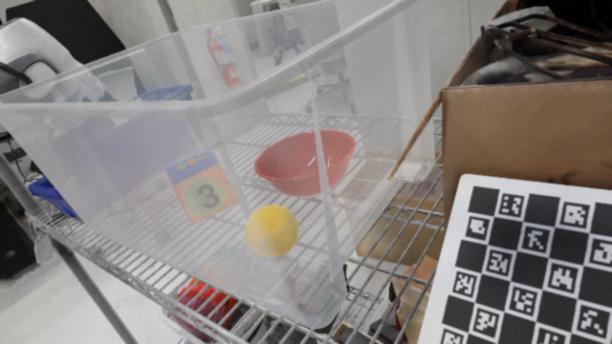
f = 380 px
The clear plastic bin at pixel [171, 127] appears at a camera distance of 27.6 cm.
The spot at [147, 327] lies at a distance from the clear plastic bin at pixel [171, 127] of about 140.0 cm.
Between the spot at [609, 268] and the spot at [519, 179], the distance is 7.9 cm.
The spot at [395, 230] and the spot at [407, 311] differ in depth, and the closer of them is the spot at [407, 311].
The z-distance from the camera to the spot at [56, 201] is 70.2 cm.
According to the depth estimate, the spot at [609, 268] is 23.5 cm from the camera.
